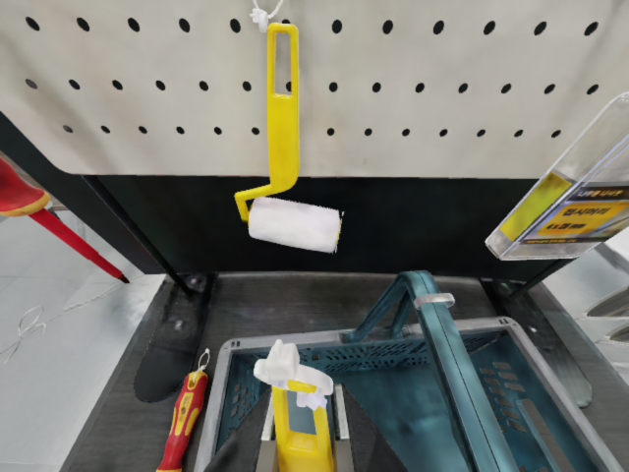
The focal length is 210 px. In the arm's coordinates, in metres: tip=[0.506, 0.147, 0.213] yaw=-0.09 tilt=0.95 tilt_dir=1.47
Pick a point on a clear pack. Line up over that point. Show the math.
Clear pack: at (555, 224)
Where the gripper would land: (311, 427)
Gap right in the image ≈ 0.143 m
Gap up in the image ≈ 0.083 m
Image right, in the arm's axes = (cos(yaw), sin(yaw)) = (cos(-0.09), sin(-0.09)) = (0.996, -0.090)
Image up, in the arm's axes = (-sin(yaw), cos(yaw)) = (0.090, 0.996)
Move = gap right × image right + gap up × image up = 0.143 × (0.996, -0.090) + 0.083 × (0.090, 0.996) = (0.150, 0.070) m
Target = tip + move = (0.506, 0.147) + (0.150, 0.070) = (0.656, 0.217) m
Length of the move = √(0.150² + 0.070²) = 0.166 m
Lined up before moving (within 0.02 m)? 0.166 ≥ 0.02, so no
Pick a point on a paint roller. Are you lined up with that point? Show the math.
Paint roller: at (289, 227)
Where the gripper would land: (311, 427)
Gap right in the image ≈ -0.018 m
Gap up in the image ≈ 0.124 m
Image right, in the arm's axes = (cos(yaw), sin(yaw)) = (cos(-0.09), sin(-0.09)) = (0.996, -0.090)
Image up, in the arm's axes = (-sin(yaw), cos(yaw)) = (0.090, 0.996)
Move = gap right × image right + gap up × image up = -0.018 × (0.996, -0.090) + 0.124 × (0.090, 0.996) = (-0.007, 0.125) m
Target = tip + move = (0.506, 0.147) + (-0.007, 0.125) = (0.499, 0.272) m
Length of the move = √((-0.007)² + 0.125²) = 0.125 m
Lined up (within 0.02 m)? 0.125 ≥ 0.02, so no
